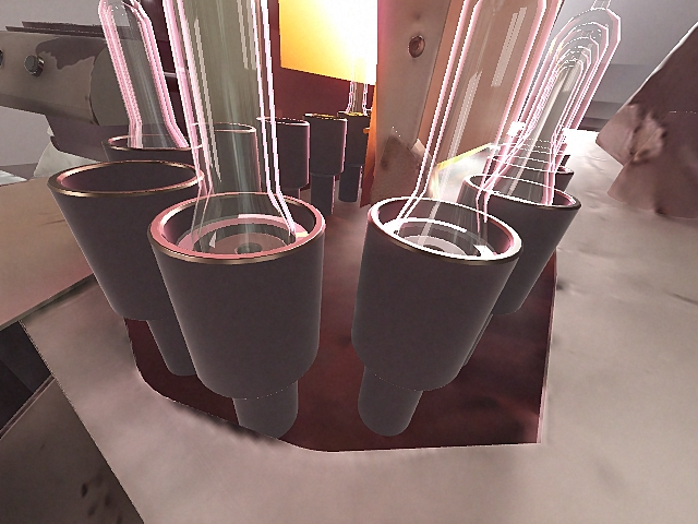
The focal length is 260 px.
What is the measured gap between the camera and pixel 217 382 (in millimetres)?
68

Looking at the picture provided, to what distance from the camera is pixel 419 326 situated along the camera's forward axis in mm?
63

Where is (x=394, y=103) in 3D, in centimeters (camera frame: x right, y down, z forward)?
(3.0, -10.6, 17.3)

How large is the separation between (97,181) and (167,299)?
4.6 centimetres

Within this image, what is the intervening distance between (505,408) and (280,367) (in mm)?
112

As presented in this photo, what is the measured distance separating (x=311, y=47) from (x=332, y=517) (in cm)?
35.9

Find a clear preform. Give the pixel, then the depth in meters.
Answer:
(136, 62), 0.098 meters

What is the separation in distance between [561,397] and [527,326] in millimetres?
86

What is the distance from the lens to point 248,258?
0.05 meters

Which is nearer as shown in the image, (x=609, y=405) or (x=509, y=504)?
(x=509, y=504)

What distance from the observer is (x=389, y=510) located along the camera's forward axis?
66mm

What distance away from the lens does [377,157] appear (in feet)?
0.65

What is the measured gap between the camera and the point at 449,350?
2.64 inches

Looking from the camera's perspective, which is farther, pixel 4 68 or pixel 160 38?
pixel 160 38

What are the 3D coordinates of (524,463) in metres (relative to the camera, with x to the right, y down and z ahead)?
(0.052, 0.059, 0.076)

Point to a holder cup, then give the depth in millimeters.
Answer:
(233, 317), 54 millimeters

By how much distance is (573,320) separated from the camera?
0.417ft

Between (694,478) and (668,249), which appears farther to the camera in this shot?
(668,249)

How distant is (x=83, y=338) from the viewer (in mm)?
100
